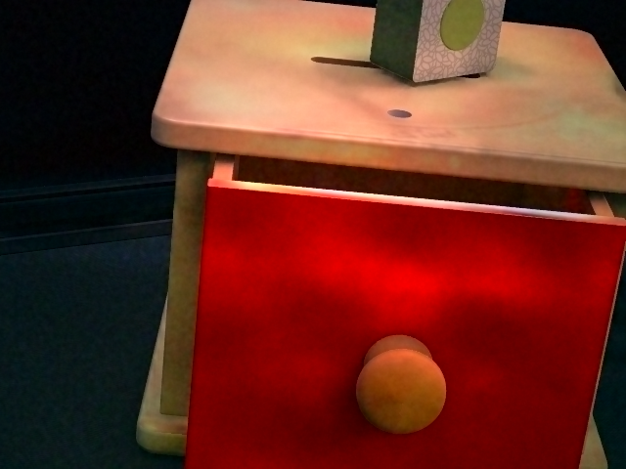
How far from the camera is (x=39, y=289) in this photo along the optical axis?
559mm

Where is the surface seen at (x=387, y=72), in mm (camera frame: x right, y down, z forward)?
(24, -53, 477)

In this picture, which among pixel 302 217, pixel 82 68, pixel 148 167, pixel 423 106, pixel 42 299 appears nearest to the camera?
pixel 302 217

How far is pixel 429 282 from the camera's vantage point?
406 mm

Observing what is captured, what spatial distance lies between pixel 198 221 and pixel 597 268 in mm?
118

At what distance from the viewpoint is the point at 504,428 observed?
0.425m

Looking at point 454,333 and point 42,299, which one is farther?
point 42,299

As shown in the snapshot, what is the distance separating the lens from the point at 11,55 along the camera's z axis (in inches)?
22.77

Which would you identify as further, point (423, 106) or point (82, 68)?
point (82, 68)

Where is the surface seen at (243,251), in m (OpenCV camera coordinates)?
(-0.019, 0.005, 0.403)

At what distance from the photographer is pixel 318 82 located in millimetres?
460

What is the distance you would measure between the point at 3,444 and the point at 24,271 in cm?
12.6

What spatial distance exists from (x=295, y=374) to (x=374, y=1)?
276 mm

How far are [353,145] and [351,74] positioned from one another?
0.198 ft

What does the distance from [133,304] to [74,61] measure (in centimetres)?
10.7

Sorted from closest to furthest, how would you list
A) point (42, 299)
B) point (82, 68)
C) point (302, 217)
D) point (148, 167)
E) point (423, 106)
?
point (302, 217) < point (423, 106) < point (42, 299) < point (82, 68) < point (148, 167)

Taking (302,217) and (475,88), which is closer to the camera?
(302,217)

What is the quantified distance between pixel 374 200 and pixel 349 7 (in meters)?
0.170

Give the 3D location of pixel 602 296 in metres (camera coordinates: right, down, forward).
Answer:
(0.080, 0.017, 0.408)

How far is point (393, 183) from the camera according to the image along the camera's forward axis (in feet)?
1.727

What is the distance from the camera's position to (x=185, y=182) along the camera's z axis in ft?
1.415

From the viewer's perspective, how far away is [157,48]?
609 millimetres

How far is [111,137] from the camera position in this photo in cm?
61.5
